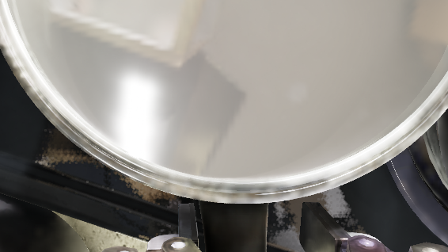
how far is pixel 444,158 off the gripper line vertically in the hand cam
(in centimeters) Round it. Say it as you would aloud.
up: two centimetres
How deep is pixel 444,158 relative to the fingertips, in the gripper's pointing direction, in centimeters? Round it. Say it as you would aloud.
three centimetres
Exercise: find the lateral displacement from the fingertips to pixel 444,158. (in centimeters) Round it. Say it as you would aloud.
right: twelve centimetres
